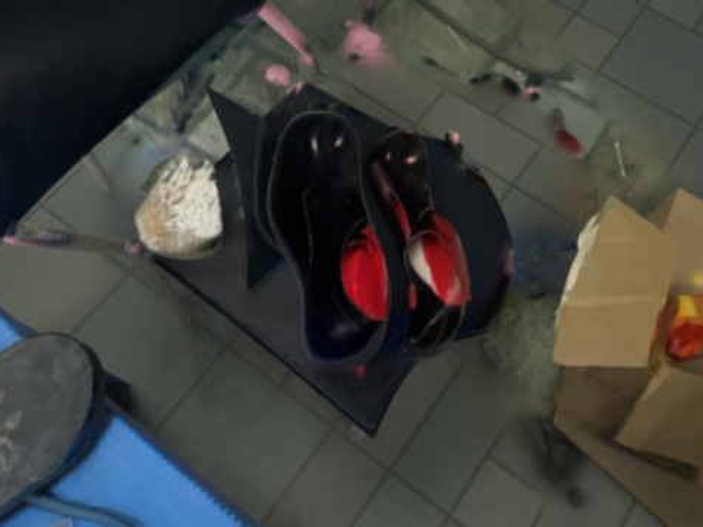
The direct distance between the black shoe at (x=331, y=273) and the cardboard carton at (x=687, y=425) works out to 45.3 centimetres.
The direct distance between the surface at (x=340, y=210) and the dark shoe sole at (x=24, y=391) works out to 31.6 centimetres.
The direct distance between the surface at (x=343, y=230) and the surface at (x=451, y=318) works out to 13.2 centimetres.
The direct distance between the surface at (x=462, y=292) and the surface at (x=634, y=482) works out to 49.1 centimetres.
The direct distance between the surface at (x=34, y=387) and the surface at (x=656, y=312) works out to 63.5 centimetres.
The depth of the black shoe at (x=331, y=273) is 61.3 centimetres.
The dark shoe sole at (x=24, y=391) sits 44.0 centimetres from the camera.
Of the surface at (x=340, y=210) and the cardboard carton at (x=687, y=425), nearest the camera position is the surface at (x=340, y=210).
